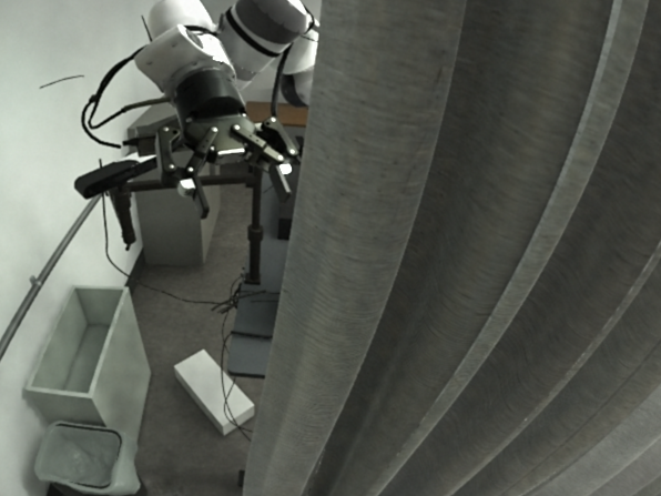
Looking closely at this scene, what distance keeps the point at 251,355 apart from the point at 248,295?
22.6 cm

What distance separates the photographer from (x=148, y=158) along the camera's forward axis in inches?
26.29

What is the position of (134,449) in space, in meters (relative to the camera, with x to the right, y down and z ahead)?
(-0.722, 0.755, 1.246)

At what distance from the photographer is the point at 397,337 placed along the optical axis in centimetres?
49.9

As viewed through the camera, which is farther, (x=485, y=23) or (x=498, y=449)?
(x=498, y=449)

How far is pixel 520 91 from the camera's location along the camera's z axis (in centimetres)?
25.7

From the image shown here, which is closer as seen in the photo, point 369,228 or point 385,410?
point 369,228

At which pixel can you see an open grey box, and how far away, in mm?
(92, 326), 1755 mm

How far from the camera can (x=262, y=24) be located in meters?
0.453

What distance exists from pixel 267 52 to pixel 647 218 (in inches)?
19.12

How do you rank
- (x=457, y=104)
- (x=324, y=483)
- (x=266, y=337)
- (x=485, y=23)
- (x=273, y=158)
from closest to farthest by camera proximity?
(x=485, y=23), (x=457, y=104), (x=273, y=158), (x=324, y=483), (x=266, y=337)

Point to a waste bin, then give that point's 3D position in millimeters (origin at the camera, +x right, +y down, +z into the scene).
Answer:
(75, 463), at (-994, 850, 1203)

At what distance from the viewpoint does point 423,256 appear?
435 mm

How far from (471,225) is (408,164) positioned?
0.303ft

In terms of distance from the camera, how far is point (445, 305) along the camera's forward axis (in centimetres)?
36.8

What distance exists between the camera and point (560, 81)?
0.759 ft

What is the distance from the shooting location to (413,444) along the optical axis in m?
0.506

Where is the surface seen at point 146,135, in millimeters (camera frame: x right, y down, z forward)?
(-222, -142, 448)

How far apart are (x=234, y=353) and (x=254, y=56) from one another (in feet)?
2.480
